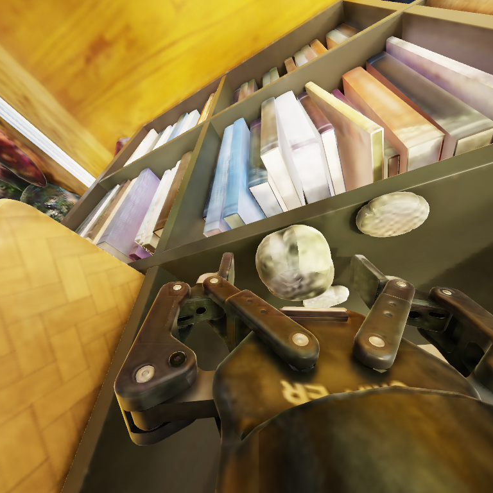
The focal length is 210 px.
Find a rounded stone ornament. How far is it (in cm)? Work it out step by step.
Location: (294, 270)
Edge pixels: (282, 229), (308, 299)
Span in pixels = sqrt((308 - 282)^2 + (299 - 229)^2) = 75 px
Physical span: about 5.5 cm
Depth = focal length * physical span / span in pixels = 210 * 5.5 / 75 = 15.4 cm
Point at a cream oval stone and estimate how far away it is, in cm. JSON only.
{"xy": [410, 207], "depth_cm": 12.8}
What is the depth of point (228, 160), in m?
0.35
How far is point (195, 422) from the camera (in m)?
0.20
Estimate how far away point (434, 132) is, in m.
0.20
